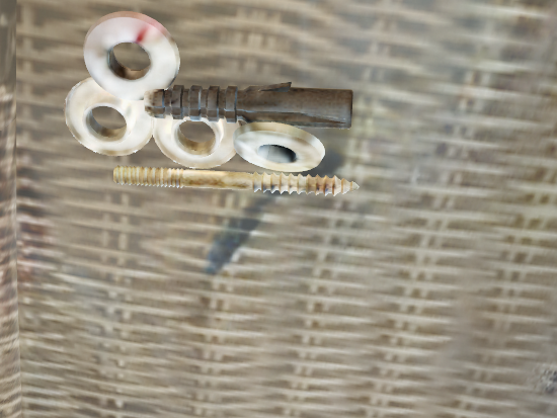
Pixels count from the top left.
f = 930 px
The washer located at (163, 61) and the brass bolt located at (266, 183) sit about 4.4 cm from each other.
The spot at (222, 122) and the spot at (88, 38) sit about 4.1 cm from each other.
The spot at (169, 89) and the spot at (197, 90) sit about 0.8 cm from each other.
